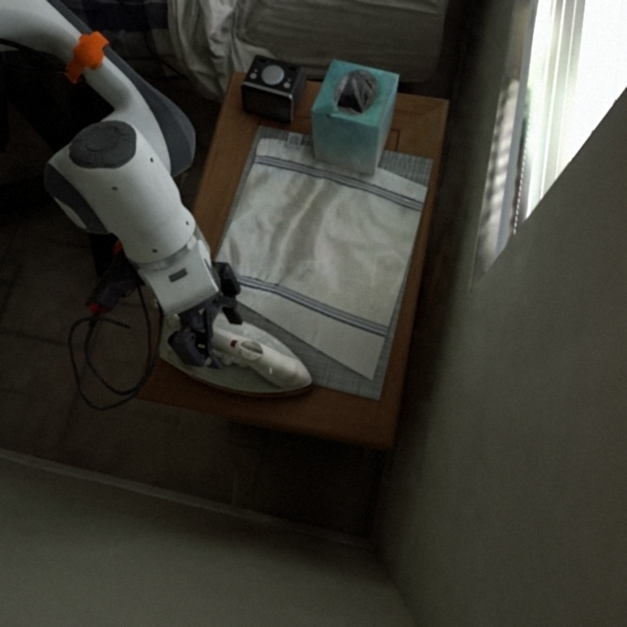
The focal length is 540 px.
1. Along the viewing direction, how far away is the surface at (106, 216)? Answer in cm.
54.8 cm.
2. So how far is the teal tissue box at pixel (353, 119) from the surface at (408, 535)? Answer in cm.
66.1 cm.
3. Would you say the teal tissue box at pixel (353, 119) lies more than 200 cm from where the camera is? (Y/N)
N.
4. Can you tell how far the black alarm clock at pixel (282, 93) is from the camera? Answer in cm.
94.7 cm.
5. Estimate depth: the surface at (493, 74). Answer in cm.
97.1 cm.
